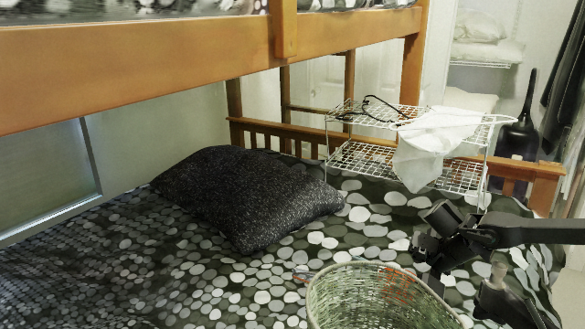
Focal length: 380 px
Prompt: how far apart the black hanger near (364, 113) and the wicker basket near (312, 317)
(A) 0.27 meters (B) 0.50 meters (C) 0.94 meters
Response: C

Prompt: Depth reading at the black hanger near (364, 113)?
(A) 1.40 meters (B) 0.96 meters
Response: A

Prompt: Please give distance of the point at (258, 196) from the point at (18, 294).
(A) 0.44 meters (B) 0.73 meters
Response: B

